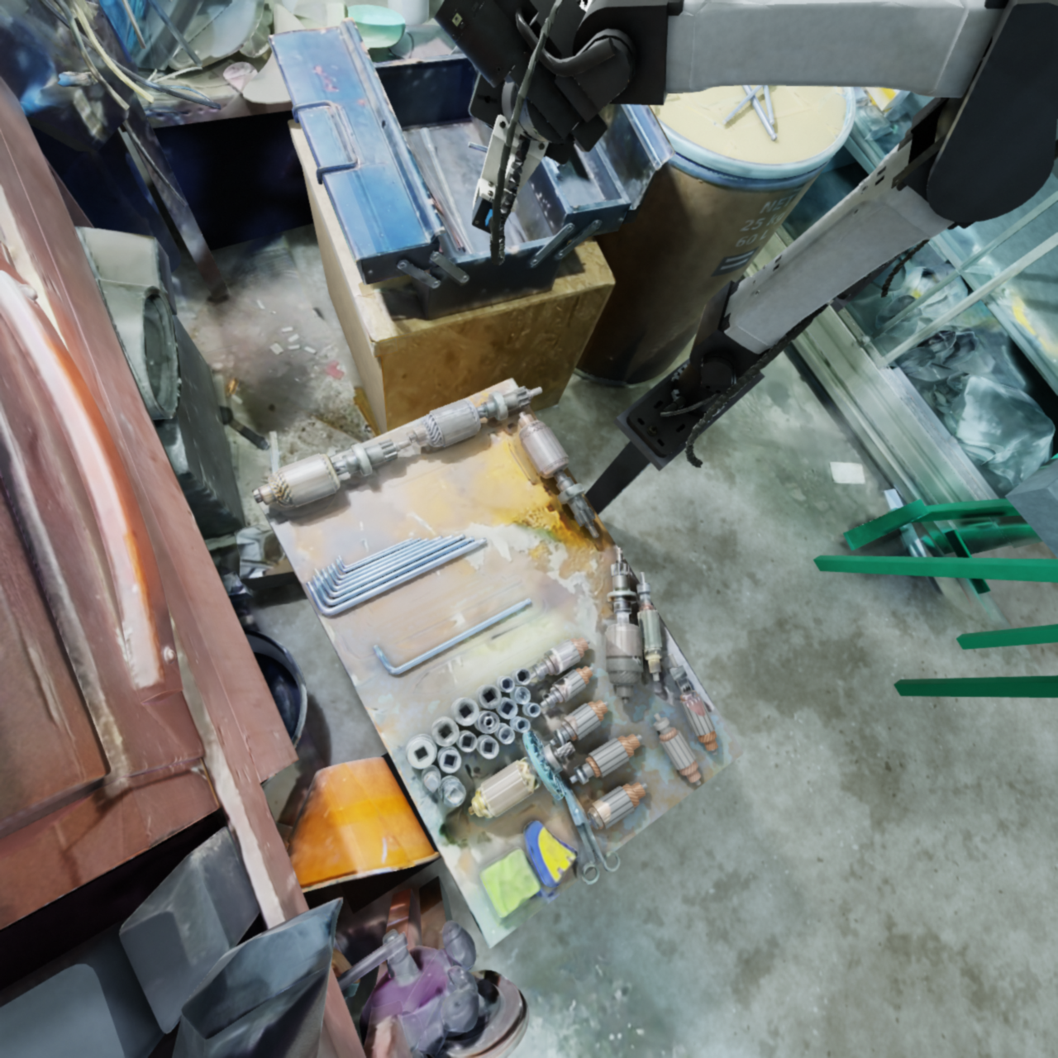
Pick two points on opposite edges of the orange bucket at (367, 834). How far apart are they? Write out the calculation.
Actual span ≈ 18.5 cm
Opposite edges: (288, 837), (410, 806)
Span in pixels = √((410 − 288)² + (837 − 806)²) = 126 px
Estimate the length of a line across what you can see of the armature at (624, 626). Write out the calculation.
Actual span ≈ 18.6 cm
Opposite edges: (624, 559), (624, 703)
Span in pixels = 703 − 559 = 144 px
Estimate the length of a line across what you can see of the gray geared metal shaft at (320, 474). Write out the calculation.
Actual span ≈ 20.5 cm
Opposite edges: (255, 499), (410, 441)
Span in pixels = √((410 − 255)² + (499 − 441)²) = 165 px
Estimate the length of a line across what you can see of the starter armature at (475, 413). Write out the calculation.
Actual span ≈ 20.6 cm
Opposite edges: (409, 440), (541, 387)
Span in pixels = √((541 − 409)² + (440 − 387)²) = 142 px
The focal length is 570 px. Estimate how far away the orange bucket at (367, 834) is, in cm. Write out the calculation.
Depth = focal length × actual span ÷ span in pixels = 570 × 18.5 ÷ 126 = 83.7 cm
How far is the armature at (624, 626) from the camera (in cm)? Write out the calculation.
Depth = focal length × actual span ÷ span in pixels = 570 × 18.6 ÷ 144 = 73.6 cm
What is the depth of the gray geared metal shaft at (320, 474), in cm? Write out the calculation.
Depth = focal length × actual span ÷ span in pixels = 570 × 20.5 ÷ 165 = 70.8 cm
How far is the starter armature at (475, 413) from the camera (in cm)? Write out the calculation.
Depth = focal length × actual span ÷ span in pixels = 570 × 20.6 ÷ 142 = 82.7 cm
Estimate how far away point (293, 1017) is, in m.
0.397
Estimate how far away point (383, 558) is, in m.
0.735
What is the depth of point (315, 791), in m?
0.900
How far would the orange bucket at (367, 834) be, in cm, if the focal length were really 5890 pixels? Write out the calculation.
Depth = focal length × actual span ÷ span in pixels = 5890 × 18.5 ÷ 126 = 864.8 cm
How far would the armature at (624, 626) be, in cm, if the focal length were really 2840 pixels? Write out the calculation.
Depth = focal length × actual span ÷ span in pixels = 2840 × 18.6 ÷ 144 = 366.8 cm
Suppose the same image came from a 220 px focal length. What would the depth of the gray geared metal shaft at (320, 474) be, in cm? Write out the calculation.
Depth = focal length × actual span ÷ span in pixels = 220 × 20.5 ÷ 165 = 27.3 cm
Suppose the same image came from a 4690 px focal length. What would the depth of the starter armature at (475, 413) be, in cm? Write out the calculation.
Depth = focal length × actual span ÷ span in pixels = 4690 × 20.6 ÷ 142 = 680.4 cm
